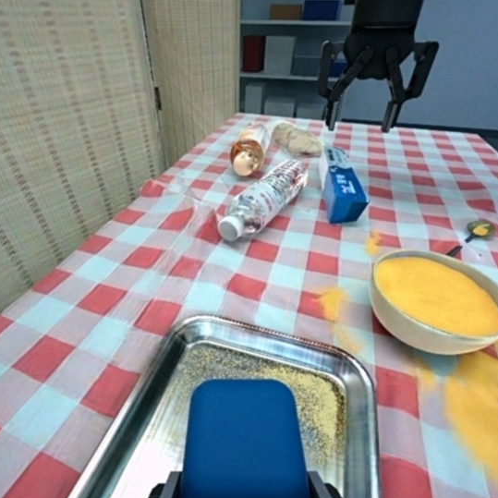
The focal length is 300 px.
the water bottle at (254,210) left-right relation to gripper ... Right
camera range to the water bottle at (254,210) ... 38.5 cm
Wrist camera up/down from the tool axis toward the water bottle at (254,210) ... Up
